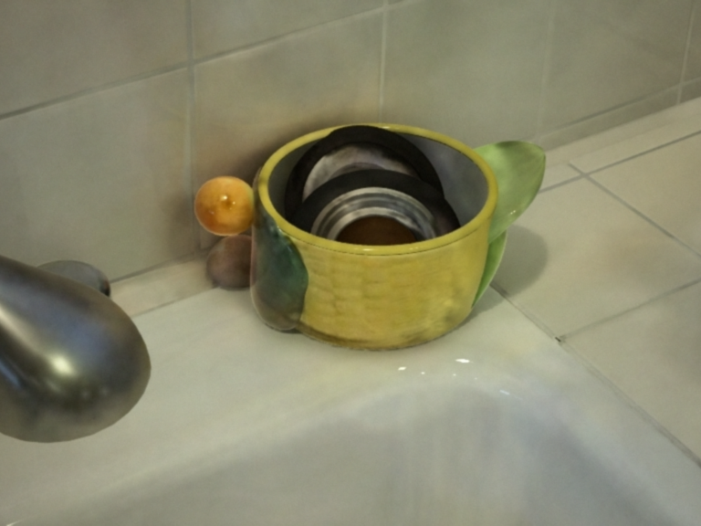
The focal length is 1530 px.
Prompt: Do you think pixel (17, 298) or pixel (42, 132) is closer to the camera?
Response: Pixel (17, 298).

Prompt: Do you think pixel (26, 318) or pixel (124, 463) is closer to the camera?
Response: Pixel (26, 318).

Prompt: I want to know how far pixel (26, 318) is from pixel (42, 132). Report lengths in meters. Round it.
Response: Approximately 0.26m.

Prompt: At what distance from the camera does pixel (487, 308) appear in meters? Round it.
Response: Approximately 0.77m.

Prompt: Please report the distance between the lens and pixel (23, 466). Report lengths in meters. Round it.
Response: Approximately 0.68m.

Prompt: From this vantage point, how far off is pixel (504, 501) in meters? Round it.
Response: Approximately 0.77m.

